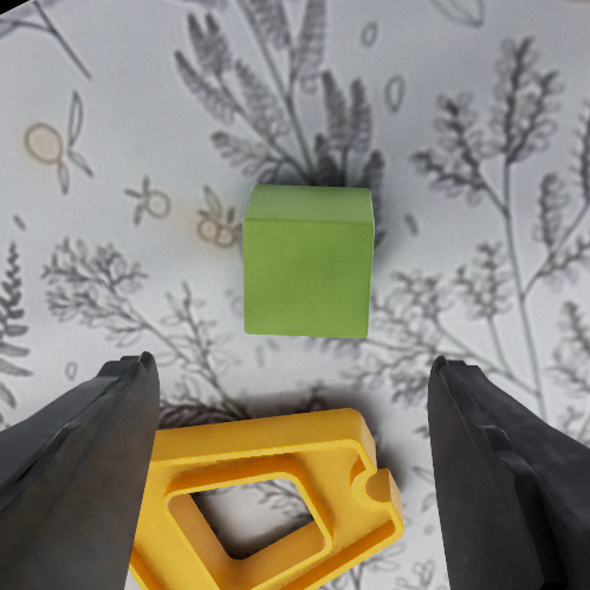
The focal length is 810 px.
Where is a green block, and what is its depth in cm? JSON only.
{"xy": [311, 280], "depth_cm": 16.3}
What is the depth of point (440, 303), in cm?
19.1
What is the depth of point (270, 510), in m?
0.219
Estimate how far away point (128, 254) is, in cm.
18.9
